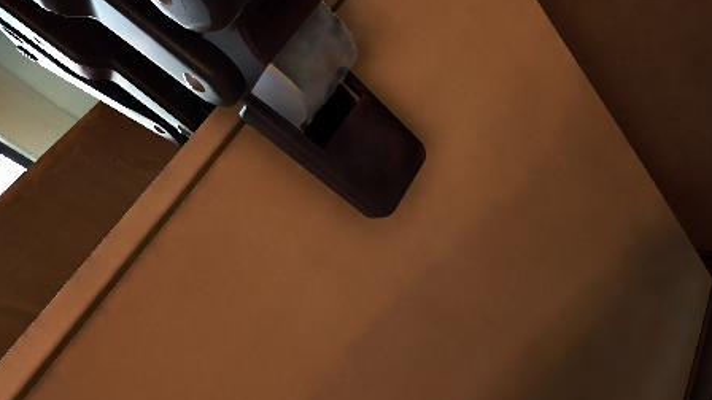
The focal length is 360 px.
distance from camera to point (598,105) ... 128 mm.
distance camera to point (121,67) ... 82 mm.
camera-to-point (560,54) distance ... 119 mm.
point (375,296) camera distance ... 83 mm.
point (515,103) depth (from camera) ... 108 mm.
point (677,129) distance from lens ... 154 mm.
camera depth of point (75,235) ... 132 mm.
